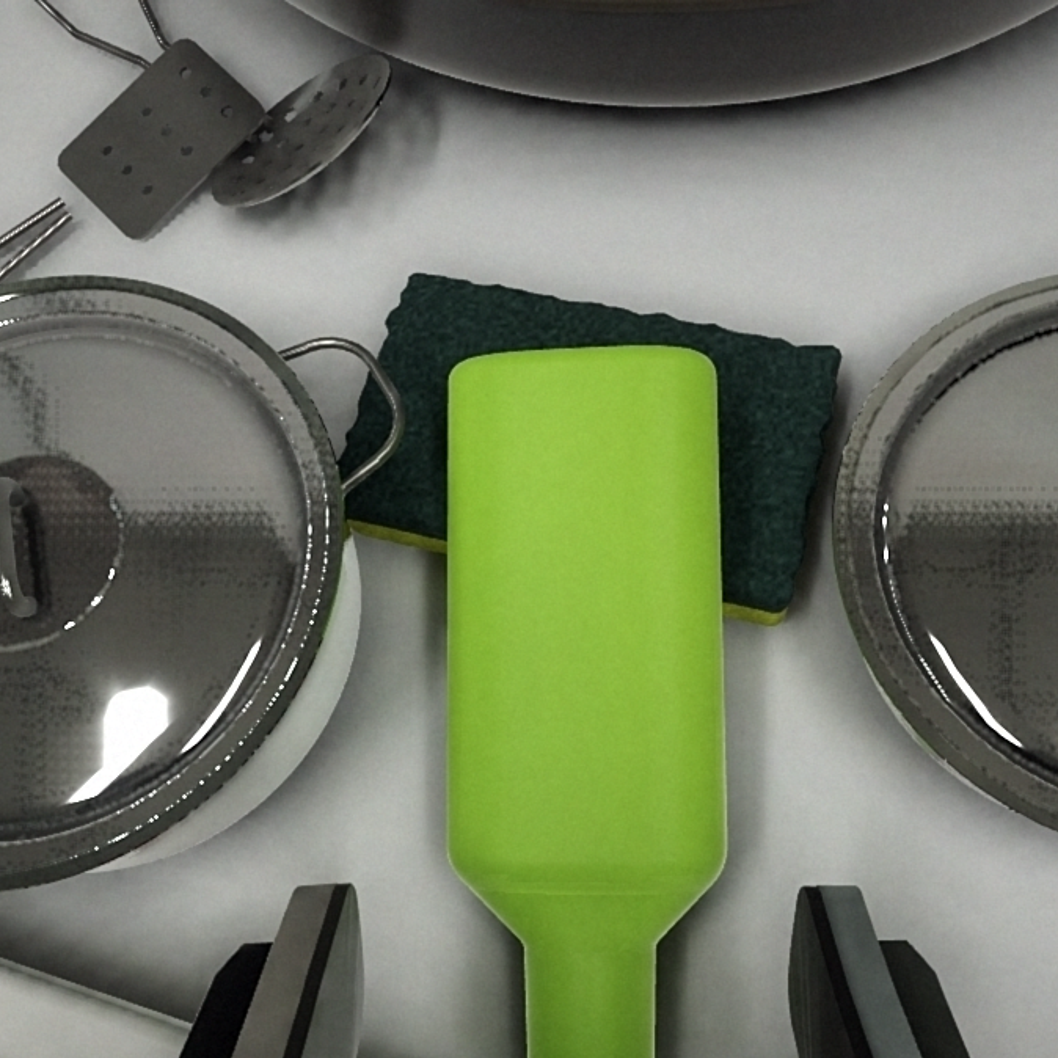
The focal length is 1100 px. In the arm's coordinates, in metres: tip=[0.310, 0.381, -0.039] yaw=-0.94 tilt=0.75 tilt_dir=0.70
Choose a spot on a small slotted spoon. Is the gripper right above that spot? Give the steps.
Small slotted spoon: pixel (314, 112)
Spot straight below the gripper: (589, 924)
Gap right in the image ≈ -0.060 m
Gap up in the image ≈ 0.172 m
Image right, in the arm's axes = (cos(yaw), sin(yaw)) = (cos(-0.94), sin(-0.94)) = (0.590, -0.808)
Image up, in the arm's axes = (-sin(yaw), cos(yaw)) = (0.808, 0.590)
Move = gap right · image right + gap up · image up = -0.060 · (0.590, -0.808) + 0.172 · (0.808, 0.590) = (0.104, 0.150) m
Target = tip + move = (0.310, 0.381) + (0.104, 0.150) = (0.414, 0.531) m
Distance to move = √(0.104² + 0.150²) = 0.183 m
Lined up (within 0.02 m)? 0.183 ≥ 0.02, so no
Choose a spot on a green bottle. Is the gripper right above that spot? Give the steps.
Green bottle: pixel (581, 498)
Spot straight below the gripper: (589, 924)
Gap right in the image ≈ 0.001 m
Gap up in the image ≈ 0.060 m
Image right, in the arm's axes = (cos(yaw), sin(yaw)) = (cos(-0.94), sin(-0.94)) = (0.590, -0.808)
Image up, in the arm's axes = (-sin(yaw), cos(yaw)) = (0.808, 0.590)
Move = gap right · image right + gap up · image up = 0.001 · (0.590, -0.808) + 0.060 · (0.808, 0.590) = (0.049, 0.035) m
Target = tip + move = (0.310, 0.381) + (0.049, 0.035) = (0.359, 0.416) m
Distance to move = √(0.049² + 0.035²) = 0.060 m
Lined up (within 0.02 m)? 0.060 ≥ 0.02, so no
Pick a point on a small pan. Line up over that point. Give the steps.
Small pan: pixel (926, 738)
Spot straight below the gripper: (589, 924)
Gap right in the image ≈ 0.051 m
Gap up in the image ≈ 0.027 m
Image right, in the arm's axes = (cos(yaw), sin(yaw)) = (cos(-0.94), sin(-0.94)) = (0.590, -0.808)
Image up, in the arm's axes = (-sin(yaw), cos(yaw)) = (0.808, 0.590)
Move = gap right · image right + gap up · image up = 0.051 · (0.590, -0.808) + 0.027 · (0.808, 0.590) = (0.052, -0.025) m
Target = tip + move = (0.310, 0.381) + (0.052, -0.025) = (0.362, 0.356) m
Distance to move = √(0.052² + (-0.025)²) = 0.058 m
Lined up before the move (within 0.02 m)? 0.058 ≥ 0.02, so no
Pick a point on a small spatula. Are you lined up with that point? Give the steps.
Small spatula: pixel (189, 115)
Spot straight below the gripper: (589, 924)
Gap right in the image ≈ -0.087 m
Gap up in the image ≈ 0.170 m
Image right, in the arm's axes = (cos(yaw), sin(yaw)) = (cos(-0.94), sin(-0.94)) = (0.590, -0.808)
Image up, in the arm's axes = (-sin(yaw), cos(yaw)) = (0.808, 0.590)
Move = gap right · image right + gap up · image up = -0.087 · (0.590, -0.808) + 0.170 · (0.808, 0.590) = (0.086, 0.171) m
Target = tip + move = (0.310, 0.381) + (0.086, 0.171) = (0.396, 0.552) m
Distance to move = √(0.086² + 0.171²) = 0.191 m
Lined up (within 0.02 m)? 0.191 ≥ 0.02, so no
